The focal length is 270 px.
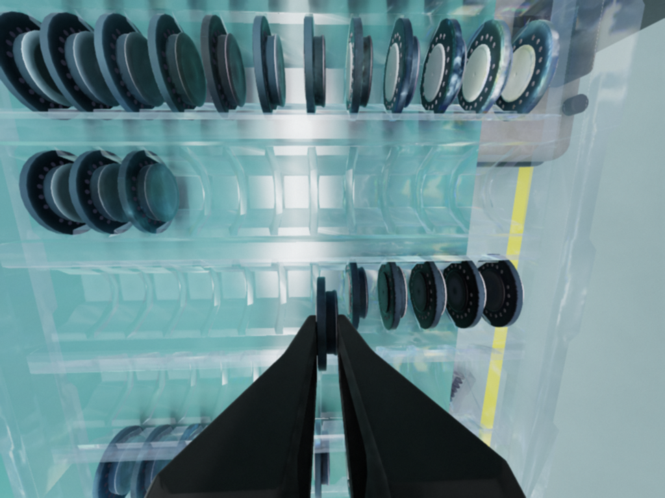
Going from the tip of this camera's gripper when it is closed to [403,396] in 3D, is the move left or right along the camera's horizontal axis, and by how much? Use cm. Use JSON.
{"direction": "right", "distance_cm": 1.7}

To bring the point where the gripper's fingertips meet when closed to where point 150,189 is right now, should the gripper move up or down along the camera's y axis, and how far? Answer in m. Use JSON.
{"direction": "up", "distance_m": 0.060}

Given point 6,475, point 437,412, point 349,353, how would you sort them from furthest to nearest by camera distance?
1. point 6,475
2. point 349,353
3. point 437,412

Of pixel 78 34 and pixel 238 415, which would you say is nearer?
pixel 238 415

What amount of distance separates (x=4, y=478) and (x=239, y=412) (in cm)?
28.4

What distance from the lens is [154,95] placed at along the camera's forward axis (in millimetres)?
128

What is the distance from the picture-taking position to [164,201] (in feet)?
0.441

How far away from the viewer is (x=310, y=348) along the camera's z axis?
0.264ft

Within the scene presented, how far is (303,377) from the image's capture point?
6.5 cm

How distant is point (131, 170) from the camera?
11.8 cm

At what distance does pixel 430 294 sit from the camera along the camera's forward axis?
0.448 ft

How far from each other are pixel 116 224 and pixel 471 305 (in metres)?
0.182

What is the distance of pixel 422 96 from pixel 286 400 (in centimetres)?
15.2

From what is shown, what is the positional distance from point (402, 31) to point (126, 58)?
0.111 meters

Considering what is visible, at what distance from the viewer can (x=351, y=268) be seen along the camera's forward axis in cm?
13.5

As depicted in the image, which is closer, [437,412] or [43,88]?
[437,412]

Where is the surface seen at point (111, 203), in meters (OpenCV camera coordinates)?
(-0.102, -0.021, 0.126)

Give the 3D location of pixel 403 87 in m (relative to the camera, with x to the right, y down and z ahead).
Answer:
(0.030, -0.067, 0.114)

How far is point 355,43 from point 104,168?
0.121m

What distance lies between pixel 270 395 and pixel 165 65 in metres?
0.130

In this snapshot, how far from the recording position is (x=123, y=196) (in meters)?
0.115

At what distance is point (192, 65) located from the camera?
123 mm

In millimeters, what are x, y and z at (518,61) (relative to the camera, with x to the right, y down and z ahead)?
(86, -87, 127)

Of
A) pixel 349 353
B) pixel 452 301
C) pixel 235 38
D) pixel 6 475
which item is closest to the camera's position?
pixel 349 353

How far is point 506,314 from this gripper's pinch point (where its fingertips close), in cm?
9.4

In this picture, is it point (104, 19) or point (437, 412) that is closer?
point (437, 412)

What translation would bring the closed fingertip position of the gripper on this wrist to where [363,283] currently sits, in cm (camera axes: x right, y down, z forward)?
(1.8, -1.6, 2.2)
